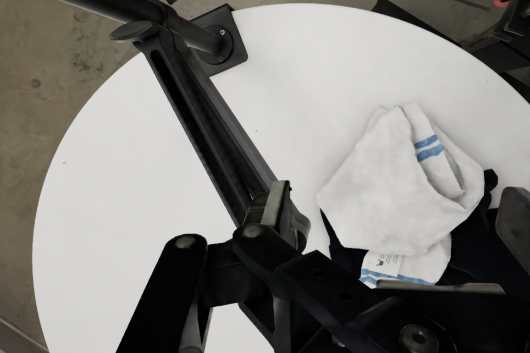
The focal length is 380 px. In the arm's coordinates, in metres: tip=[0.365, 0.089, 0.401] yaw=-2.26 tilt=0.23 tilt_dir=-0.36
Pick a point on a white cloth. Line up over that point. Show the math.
White cloth: at (399, 194)
Where the gripper would land: (359, 128)
Error right in the image ≈ 0.051 m
Error up in the image ≈ -0.077 m
Image right, in the arm's axes = (cos(yaw), sin(yaw)) = (cos(-2.26), sin(-2.26)) = (-0.636, -0.772)
Image up, in the arm's axes = (-sin(yaw), cos(yaw)) = (0.772, -0.636)
Move = error right × image right + error up × image up = 0.051 × (-0.636, -0.772) + (-0.077) × (0.772, -0.636) = (-0.092, 0.010) m
Target = tip + move = (0.365, 0.089) + (-0.092, 0.010) = (0.273, 0.099) m
Length of the move = √((-0.092)² + 0.010²) = 0.093 m
Lined up already (within 0.02 m)? 0.093 ≥ 0.02, so no
